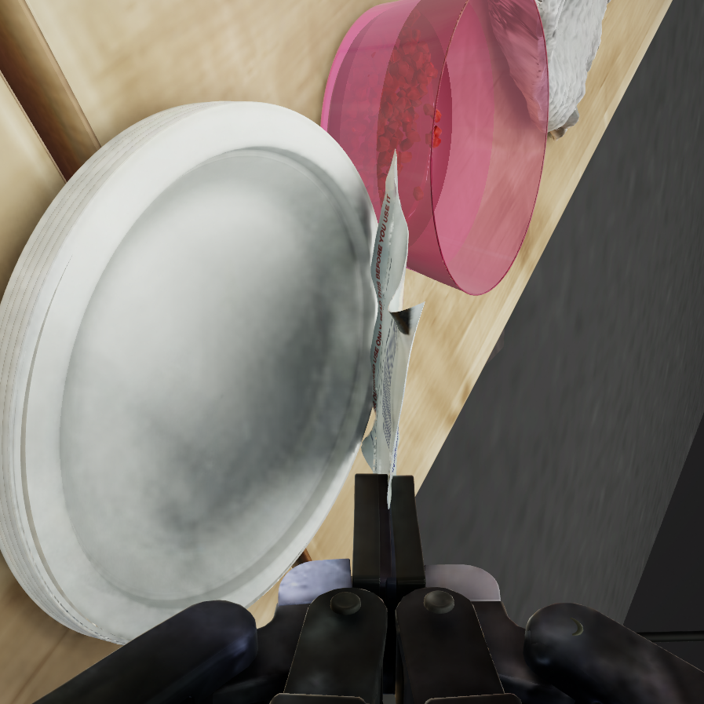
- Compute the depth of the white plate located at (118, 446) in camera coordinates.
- 0.209 metres
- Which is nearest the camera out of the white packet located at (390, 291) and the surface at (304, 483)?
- the white packet located at (390, 291)
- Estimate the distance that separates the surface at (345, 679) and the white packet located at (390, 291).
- 0.100 metres
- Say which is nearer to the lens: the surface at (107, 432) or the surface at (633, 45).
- the surface at (107, 432)
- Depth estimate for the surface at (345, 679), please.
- 0.107 metres
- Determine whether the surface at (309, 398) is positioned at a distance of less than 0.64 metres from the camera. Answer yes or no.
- yes
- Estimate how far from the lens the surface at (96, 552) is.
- 0.201 metres
